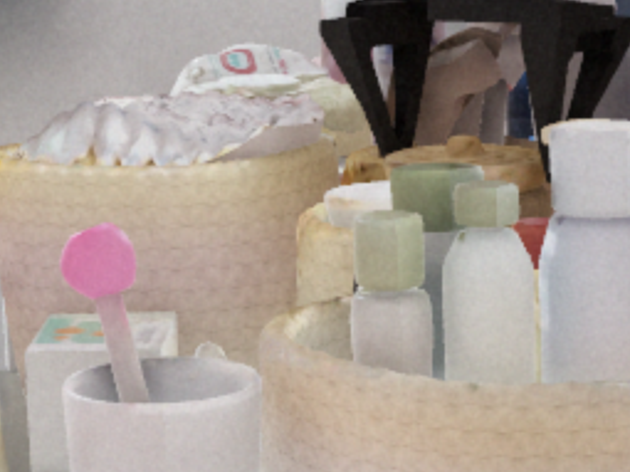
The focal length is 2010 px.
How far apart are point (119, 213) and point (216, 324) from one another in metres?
0.066

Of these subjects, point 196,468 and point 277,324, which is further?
point 277,324

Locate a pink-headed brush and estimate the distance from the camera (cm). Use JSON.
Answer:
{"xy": [87, 253], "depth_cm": 71.5}

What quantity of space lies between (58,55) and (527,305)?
2023 mm

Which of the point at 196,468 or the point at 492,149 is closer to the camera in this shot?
the point at 196,468

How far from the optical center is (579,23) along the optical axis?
0.883m

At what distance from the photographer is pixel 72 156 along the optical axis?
3.045ft

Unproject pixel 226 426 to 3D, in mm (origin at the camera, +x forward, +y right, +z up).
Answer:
(669, -30, -64)

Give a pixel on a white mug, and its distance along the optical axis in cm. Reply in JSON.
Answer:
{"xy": [171, 455], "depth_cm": 66.2}

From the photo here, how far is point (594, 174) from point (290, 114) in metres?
0.339

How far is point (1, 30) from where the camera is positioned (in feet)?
8.674

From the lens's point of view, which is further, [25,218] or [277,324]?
[25,218]

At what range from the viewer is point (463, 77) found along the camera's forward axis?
0.995 m

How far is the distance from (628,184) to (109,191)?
286 millimetres

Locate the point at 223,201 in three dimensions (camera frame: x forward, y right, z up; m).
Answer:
(0.902, -0.041, 0.016)

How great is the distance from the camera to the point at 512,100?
1.653m

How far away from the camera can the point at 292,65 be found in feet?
5.765

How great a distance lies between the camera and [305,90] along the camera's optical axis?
166.6 centimetres

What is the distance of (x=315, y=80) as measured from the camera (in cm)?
172.9

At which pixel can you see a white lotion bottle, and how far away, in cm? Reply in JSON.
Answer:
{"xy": [581, 253], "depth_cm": 70.1}
